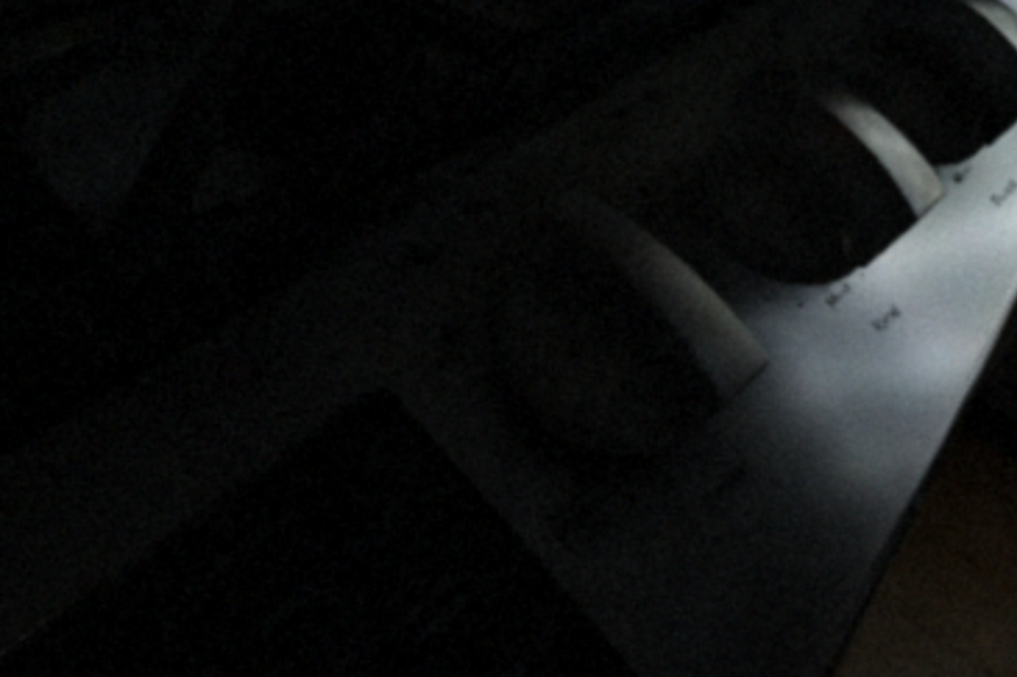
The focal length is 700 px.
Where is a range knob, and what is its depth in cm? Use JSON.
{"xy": [606, 371], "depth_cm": 14.1}
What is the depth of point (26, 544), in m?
0.128
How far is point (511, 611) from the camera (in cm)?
14.1
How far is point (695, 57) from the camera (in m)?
0.214
